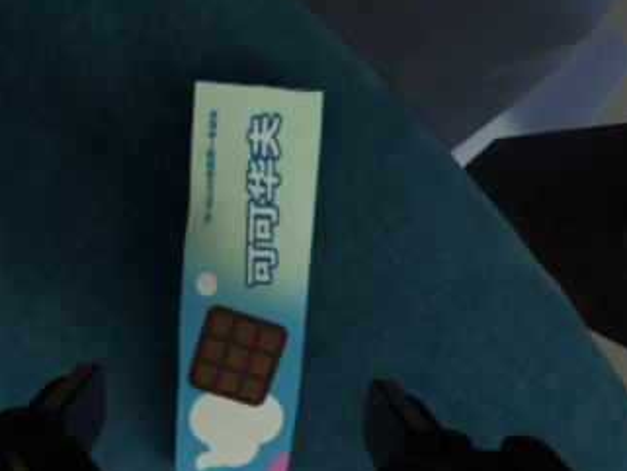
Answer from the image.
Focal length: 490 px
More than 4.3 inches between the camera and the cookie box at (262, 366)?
Yes.
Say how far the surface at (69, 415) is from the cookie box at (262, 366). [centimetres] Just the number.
11.4
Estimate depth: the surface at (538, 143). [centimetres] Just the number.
52.6
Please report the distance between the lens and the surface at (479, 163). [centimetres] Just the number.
62.7
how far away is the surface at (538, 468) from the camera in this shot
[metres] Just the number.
0.091
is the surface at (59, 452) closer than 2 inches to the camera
No.
